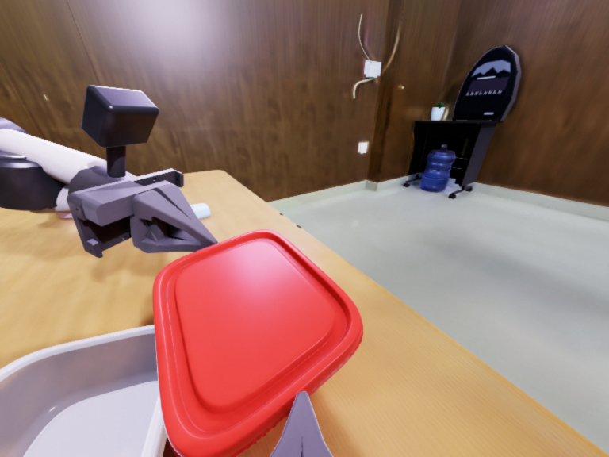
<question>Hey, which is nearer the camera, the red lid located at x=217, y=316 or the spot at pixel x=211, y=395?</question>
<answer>spot at pixel x=211, y=395</answer>
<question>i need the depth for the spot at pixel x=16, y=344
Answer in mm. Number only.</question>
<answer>204</answer>
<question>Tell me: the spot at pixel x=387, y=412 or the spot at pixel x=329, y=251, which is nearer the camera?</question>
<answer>spot at pixel x=387, y=412</answer>
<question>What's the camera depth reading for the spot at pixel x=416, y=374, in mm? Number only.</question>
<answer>178</answer>
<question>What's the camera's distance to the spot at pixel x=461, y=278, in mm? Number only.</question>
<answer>942</answer>
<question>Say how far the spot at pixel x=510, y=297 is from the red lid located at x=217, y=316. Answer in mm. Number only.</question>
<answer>1161</answer>
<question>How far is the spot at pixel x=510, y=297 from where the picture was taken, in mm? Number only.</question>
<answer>840</answer>
